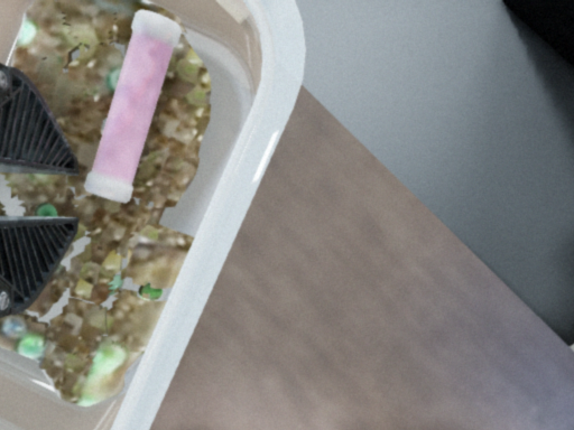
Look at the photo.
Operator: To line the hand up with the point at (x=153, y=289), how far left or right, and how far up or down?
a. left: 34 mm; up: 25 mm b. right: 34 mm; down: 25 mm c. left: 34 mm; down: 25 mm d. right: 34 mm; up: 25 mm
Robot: b
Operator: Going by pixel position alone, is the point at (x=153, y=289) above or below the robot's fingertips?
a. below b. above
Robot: a
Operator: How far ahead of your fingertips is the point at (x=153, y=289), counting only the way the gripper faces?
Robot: 8 mm
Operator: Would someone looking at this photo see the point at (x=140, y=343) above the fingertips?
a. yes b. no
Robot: b
